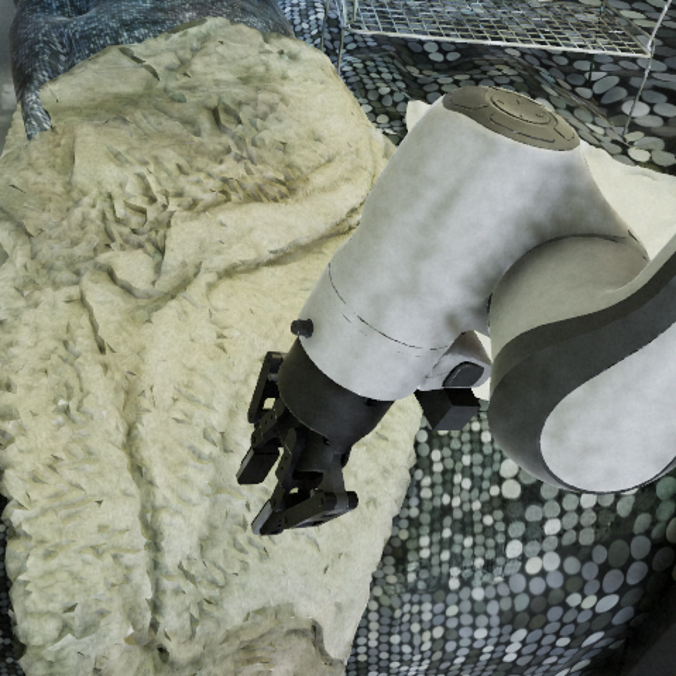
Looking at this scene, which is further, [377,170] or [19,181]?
[377,170]

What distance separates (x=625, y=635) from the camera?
0.993 metres

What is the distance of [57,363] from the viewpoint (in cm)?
77.7

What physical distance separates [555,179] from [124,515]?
52.8cm

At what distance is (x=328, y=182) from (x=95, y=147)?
29.6 cm

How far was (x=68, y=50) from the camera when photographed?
3.610ft

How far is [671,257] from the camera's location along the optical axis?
304 millimetres

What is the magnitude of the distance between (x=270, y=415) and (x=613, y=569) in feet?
1.891

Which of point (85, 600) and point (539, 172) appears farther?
point (85, 600)

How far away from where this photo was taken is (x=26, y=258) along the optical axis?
84.2cm

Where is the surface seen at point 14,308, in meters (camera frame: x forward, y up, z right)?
(0.811, 0.032, -0.340)

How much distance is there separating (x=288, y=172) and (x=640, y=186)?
63.9cm

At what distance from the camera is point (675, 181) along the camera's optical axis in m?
1.234

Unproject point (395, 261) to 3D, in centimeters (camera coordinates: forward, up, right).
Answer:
(38.7, 4.0, 3.0)

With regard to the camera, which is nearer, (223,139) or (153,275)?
(153,275)

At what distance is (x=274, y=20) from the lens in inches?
48.87

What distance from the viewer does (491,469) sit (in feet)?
2.891
